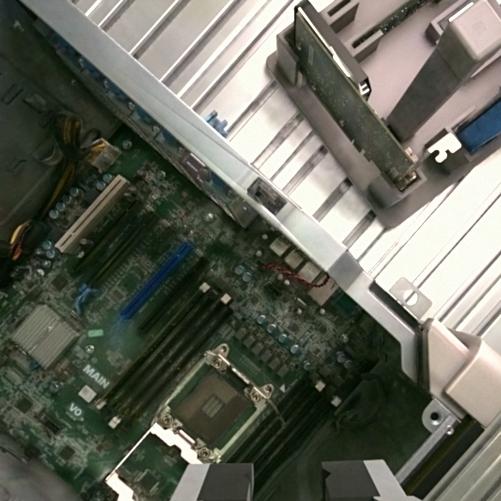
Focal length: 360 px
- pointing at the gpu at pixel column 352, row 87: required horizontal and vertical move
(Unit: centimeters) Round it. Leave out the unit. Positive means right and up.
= [5, 20]
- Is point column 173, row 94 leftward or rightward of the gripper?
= left
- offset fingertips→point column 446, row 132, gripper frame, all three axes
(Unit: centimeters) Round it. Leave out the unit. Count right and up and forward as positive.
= [15, 18, 23]
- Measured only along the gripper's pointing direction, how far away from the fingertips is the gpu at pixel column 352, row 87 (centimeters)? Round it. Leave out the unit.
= 19
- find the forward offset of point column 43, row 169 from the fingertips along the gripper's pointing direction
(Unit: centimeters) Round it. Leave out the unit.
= 22
